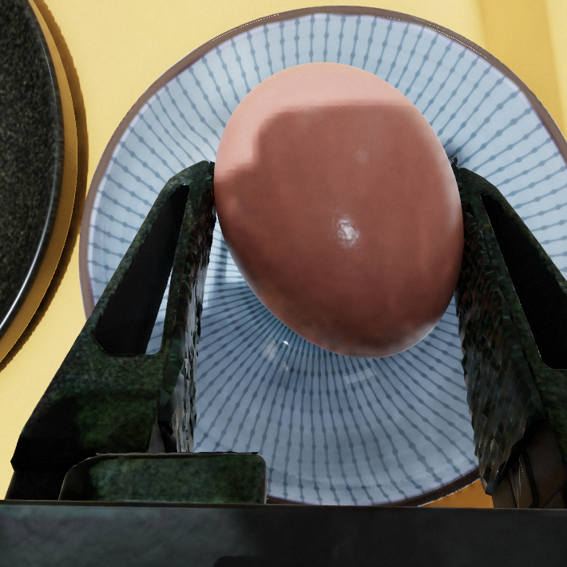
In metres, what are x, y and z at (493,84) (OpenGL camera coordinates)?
(0.050, 0.047, -0.139)

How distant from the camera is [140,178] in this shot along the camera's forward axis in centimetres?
15.0

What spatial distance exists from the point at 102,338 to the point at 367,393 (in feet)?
0.335

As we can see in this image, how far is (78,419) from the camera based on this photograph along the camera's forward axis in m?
0.069

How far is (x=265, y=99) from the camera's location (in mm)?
99

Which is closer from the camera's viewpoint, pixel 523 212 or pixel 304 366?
pixel 523 212

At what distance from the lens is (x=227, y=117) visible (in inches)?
6.37

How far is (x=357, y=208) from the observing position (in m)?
0.088

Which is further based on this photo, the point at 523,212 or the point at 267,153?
the point at 523,212

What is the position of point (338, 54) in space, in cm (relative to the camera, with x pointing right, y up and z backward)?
(1.4, 5.9, -15.1)

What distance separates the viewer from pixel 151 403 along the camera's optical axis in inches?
2.79

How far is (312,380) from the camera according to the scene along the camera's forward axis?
17.4 centimetres

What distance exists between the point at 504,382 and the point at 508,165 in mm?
87

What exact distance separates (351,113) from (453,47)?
59 mm

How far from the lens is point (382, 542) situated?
4.9 centimetres

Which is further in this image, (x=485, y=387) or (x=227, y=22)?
(x=227, y=22)

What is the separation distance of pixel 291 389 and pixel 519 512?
0.123 meters

